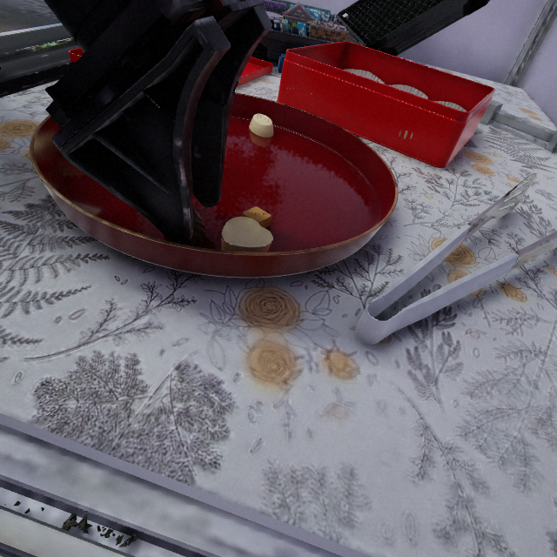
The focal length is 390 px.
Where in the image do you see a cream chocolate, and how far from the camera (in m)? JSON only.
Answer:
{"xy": [257, 123], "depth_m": 0.428}

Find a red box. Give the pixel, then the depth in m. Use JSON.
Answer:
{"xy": [383, 106], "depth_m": 0.461}

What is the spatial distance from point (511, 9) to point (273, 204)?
996 millimetres

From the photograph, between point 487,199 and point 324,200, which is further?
point 487,199

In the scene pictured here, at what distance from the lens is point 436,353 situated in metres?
0.24

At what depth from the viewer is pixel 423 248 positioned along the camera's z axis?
324 millimetres

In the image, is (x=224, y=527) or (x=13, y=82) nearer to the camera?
(x=224, y=527)

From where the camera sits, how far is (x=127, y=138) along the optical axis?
20.2 cm

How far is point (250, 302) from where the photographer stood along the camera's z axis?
0.24 metres

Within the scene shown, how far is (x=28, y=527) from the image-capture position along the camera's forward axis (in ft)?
0.49

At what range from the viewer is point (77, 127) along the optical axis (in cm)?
18.3

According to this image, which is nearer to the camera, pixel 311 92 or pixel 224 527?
pixel 224 527

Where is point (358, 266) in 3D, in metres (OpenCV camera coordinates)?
(0.060, -0.009, 0.288)

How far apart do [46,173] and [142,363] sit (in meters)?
0.18

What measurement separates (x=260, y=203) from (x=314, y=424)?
0.638 feet

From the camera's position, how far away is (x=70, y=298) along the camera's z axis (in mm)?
219

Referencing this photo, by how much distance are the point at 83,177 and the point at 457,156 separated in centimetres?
44.7

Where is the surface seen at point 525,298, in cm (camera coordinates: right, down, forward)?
(19.0, 1.5, 29.7)

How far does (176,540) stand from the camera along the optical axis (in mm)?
155
